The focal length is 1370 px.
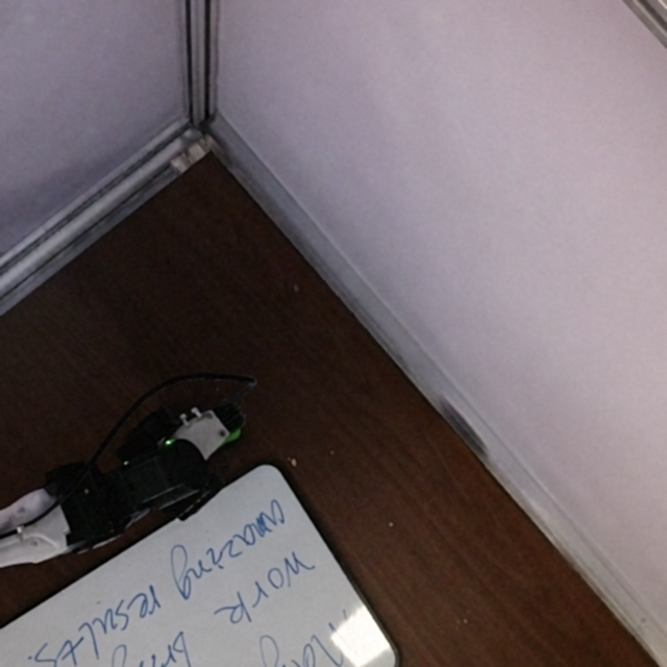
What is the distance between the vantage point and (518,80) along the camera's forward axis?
0.98m

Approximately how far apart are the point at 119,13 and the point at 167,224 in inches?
14.99

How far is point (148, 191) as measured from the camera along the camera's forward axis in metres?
1.73

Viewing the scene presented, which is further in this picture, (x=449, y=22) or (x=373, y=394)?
(x=373, y=394)

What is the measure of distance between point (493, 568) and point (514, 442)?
15.4cm

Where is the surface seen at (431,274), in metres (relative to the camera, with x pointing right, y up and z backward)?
(0.106, 0.063, -1.468)

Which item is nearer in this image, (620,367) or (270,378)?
(620,367)

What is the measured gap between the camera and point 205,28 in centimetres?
147.8

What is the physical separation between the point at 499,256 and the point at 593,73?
1.279ft

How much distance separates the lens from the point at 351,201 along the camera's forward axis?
1.53 m

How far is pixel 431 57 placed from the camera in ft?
3.52

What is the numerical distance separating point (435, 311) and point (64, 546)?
498 mm

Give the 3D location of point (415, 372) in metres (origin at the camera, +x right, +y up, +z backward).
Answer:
(0.101, -0.048, -1.692)

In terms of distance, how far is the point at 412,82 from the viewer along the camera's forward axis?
114.2 centimetres

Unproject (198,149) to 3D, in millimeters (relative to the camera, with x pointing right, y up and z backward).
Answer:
(-169, 231, -1717)

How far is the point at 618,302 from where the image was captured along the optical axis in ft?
3.62

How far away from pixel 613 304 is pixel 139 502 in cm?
53.2

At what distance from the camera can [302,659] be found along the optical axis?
5.249 feet

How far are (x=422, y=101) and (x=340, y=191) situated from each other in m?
0.39

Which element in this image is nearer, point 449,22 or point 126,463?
point 449,22

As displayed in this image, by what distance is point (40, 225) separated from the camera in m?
1.73

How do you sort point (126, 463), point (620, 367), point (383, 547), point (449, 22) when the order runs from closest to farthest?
1. point (449, 22)
2. point (620, 367)
3. point (126, 463)
4. point (383, 547)

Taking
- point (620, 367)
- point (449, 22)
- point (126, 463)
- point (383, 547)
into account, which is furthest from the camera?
point (383, 547)
